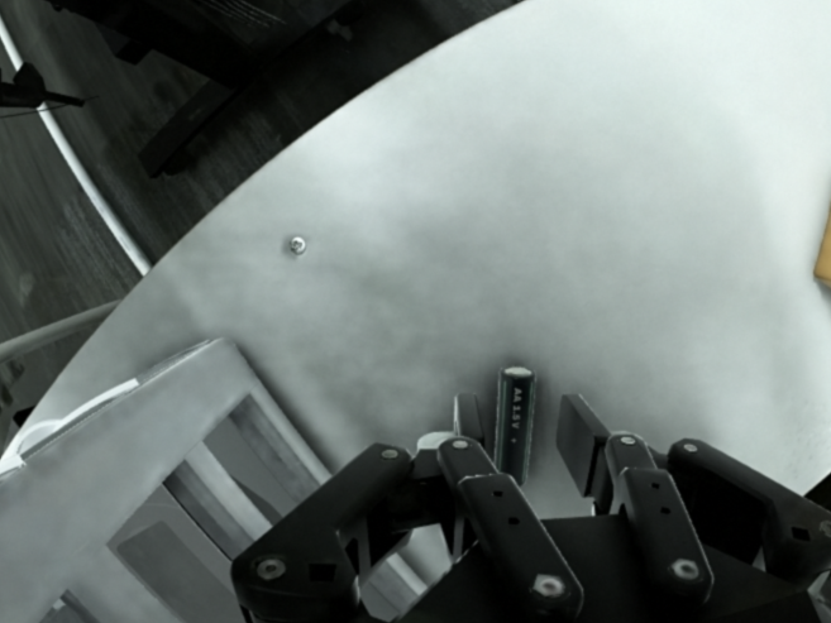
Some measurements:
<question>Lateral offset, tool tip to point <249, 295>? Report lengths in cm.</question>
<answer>10.5cm left</answer>
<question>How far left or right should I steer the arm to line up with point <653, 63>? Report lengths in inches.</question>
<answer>2.2in right</answer>
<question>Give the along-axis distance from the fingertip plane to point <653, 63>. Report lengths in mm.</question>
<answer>19mm</answer>
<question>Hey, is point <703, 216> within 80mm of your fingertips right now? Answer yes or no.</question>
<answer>no</answer>
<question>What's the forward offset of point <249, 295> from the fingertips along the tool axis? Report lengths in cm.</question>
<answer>2.0cm</answer>
